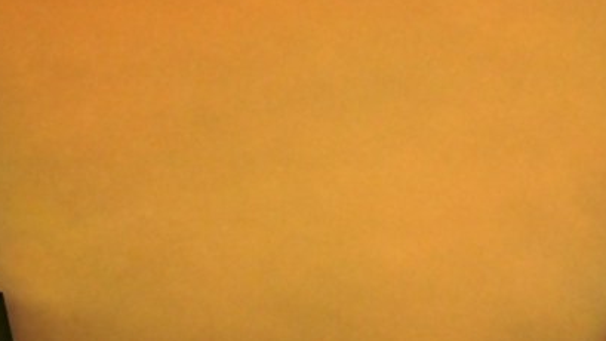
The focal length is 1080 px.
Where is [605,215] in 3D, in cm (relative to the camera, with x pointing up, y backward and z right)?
(-0.4, -9.5, 2.7)

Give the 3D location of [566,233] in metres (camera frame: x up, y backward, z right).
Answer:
(-0.006, -0.097, 0.024)

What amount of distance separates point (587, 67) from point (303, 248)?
0.031m

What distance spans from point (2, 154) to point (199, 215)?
1.8 centimetres

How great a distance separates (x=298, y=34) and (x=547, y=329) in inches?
1.49

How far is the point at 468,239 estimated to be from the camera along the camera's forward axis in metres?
0.098

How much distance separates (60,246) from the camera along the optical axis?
102mm

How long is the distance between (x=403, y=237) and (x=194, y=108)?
0.022m

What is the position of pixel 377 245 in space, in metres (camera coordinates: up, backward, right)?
(-0.007, -0.099, 0.007)

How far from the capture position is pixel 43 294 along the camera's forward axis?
0.343 feet

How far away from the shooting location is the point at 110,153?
9.6 centimetres

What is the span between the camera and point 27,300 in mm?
105

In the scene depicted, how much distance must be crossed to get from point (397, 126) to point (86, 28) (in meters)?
0.027

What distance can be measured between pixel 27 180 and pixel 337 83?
2.9 centimetres

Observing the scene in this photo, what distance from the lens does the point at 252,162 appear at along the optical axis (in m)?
0.096

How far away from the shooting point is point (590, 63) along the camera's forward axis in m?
0.087

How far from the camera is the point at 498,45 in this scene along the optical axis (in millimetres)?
87

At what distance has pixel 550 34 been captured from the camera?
85mm
